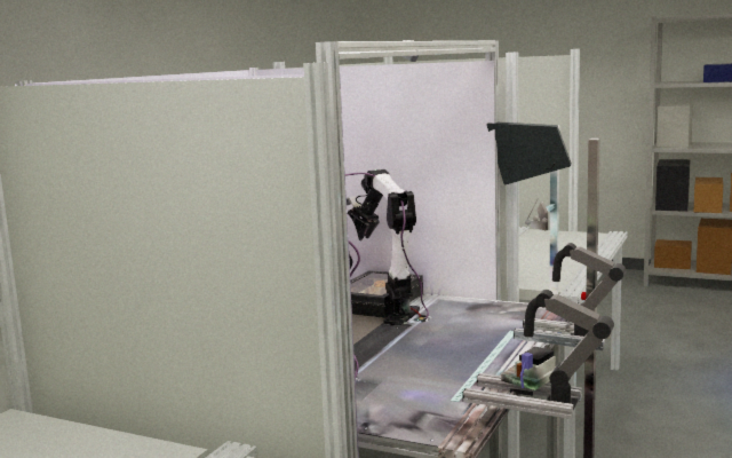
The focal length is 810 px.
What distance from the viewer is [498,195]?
314.2 cm

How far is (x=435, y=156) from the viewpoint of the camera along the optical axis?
3.183m

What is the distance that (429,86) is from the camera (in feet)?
10.283

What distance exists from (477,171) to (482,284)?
0.450 metres

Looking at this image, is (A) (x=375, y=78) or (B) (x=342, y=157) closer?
(B) (x=342, y=157)

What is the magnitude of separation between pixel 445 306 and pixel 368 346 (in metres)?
0.506

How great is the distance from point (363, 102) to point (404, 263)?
0.717 metres

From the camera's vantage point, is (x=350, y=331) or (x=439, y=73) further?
(x=439, y=73)

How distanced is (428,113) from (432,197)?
1.079 feet

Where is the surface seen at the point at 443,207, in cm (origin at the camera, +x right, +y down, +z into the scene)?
(30.5, -8.4, 321.4)

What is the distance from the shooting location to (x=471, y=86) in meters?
3.064

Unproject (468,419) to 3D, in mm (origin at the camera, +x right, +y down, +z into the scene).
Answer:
(271, 504, 2154)

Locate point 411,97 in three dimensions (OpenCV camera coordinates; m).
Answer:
(0.176, -0.511, 3.175)

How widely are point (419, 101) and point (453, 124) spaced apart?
0.540 feet

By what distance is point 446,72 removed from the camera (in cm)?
309.4

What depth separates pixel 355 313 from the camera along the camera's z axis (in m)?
3.091

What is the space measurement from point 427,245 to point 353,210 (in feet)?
1.148

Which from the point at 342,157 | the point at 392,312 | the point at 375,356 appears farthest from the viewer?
the point at 392,312

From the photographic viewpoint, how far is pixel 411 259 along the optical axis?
3320 mm

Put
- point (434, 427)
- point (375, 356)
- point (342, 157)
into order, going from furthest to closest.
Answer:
1. point (375, 356)
2. point (434, 427)
3. point (342, 157)

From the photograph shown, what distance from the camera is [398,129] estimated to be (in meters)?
3.225

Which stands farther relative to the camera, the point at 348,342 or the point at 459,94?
the point at 459,94

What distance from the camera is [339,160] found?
1.940 m
